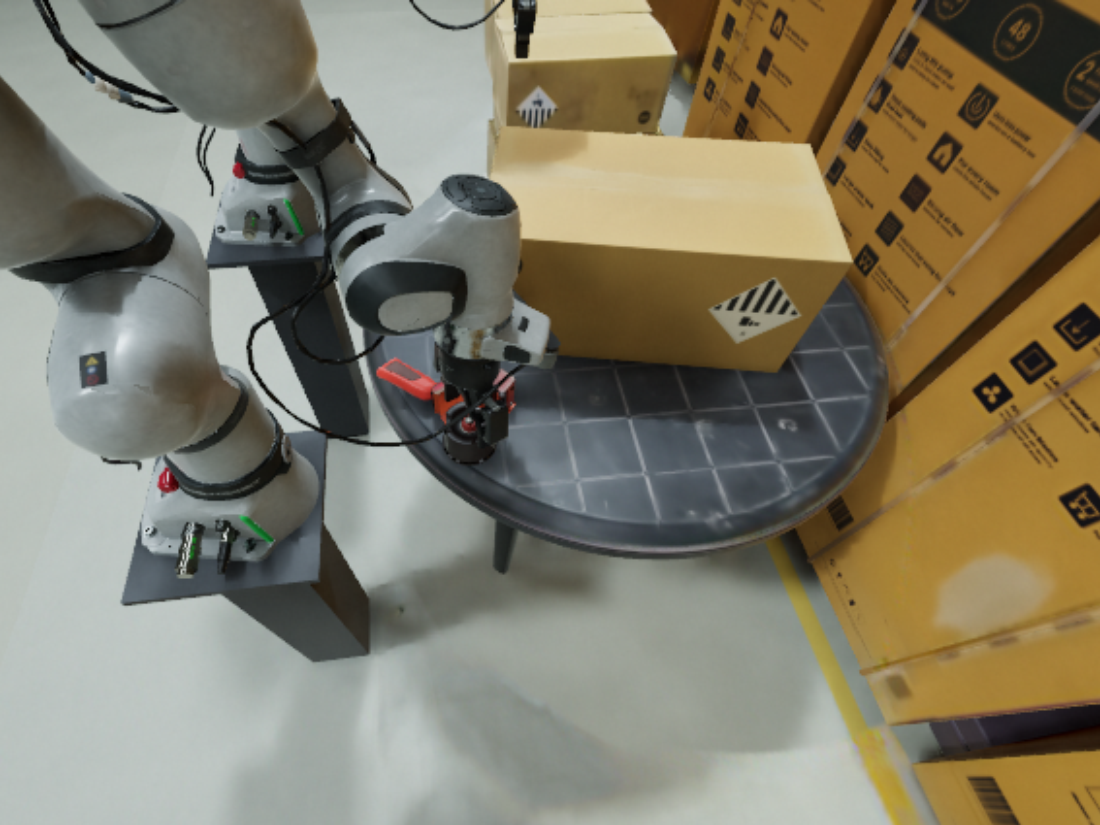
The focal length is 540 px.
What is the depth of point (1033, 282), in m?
0.776
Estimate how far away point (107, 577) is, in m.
1.386
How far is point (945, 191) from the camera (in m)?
0.846
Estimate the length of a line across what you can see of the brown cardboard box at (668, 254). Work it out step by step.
Real size ≈ 36.2 cm
Edges: (662, 362), (676, 136)
Size in pixels = √((676 - 662)² + (362 - 136)²) = 226 px
